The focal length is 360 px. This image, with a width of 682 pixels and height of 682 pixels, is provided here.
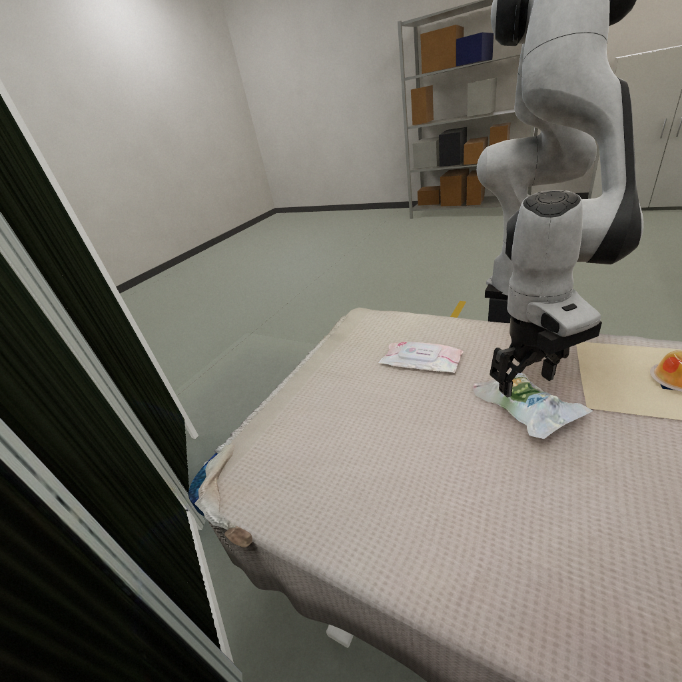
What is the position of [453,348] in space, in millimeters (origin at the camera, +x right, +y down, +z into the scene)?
(270, 18, 870)

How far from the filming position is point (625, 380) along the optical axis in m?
0.711

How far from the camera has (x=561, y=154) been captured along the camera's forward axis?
0.810 meters

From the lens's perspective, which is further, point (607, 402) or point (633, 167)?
point (607, 402)

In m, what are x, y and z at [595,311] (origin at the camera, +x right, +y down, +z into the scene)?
(0.364, -0.042, 0.519)

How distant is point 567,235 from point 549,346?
0.155 meters

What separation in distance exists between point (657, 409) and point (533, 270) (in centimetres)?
38.1

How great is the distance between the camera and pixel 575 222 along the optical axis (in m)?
0.480

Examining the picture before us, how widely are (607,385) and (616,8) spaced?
2.060 ft

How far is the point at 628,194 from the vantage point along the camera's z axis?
522 millimetres

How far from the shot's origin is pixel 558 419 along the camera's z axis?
24.91 inches

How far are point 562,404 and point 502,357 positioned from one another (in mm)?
160

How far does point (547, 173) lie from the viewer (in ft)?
2.781

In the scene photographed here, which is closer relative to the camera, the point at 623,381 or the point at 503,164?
the point at 623,381

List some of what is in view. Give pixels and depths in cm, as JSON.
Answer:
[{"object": "silver snack bag", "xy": [551, 409], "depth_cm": 64.5}]

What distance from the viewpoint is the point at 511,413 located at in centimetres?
68.4

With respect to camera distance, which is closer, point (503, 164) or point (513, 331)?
point (513, 331)

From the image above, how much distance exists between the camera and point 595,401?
681mm
